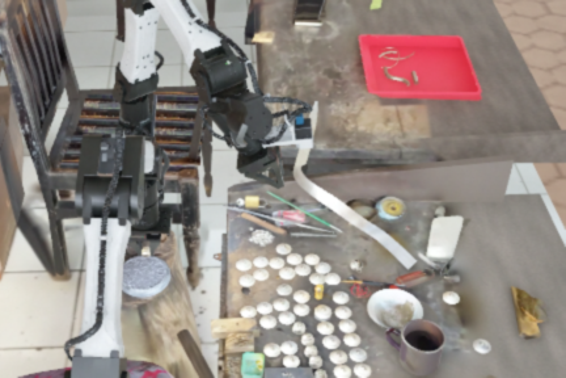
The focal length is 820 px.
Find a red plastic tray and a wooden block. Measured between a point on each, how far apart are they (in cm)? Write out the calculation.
Red plastic tray: pixel (404, 78), depth ~ 193.5 cm
Wooden block: pixel (244, 341), depth ~ 135.2 cm
Difference in the image plane ~ 64.0 cm
Depth difference = 193.5 - 135.2 = 58.3 cm
Distance = sqrt(difference in the image plane**2 + depth difference**2) = sqrt(64.0**2 + 58.3**2) = 86.6 cm
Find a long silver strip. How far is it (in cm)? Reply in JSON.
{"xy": [343, 210], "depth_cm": 156.0}
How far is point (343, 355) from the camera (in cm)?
134.3
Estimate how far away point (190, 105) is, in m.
2.54
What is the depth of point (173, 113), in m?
2.52
